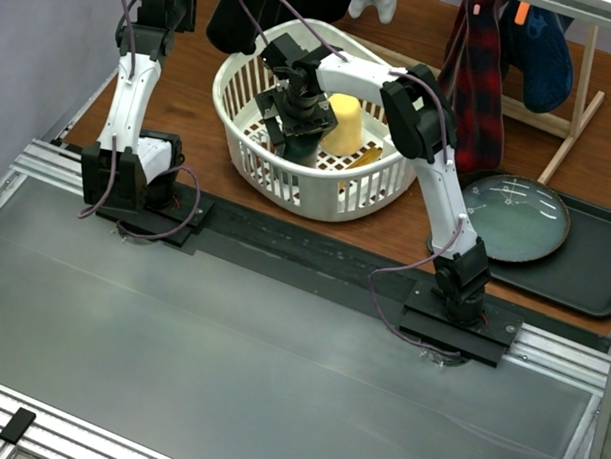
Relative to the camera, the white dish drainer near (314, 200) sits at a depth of 295 cm.
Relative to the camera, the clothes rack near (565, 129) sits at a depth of 313 cm.
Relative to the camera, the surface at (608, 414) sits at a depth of 241 cm.
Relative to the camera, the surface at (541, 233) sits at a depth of 298 cm.
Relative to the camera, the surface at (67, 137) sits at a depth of 315 cm.
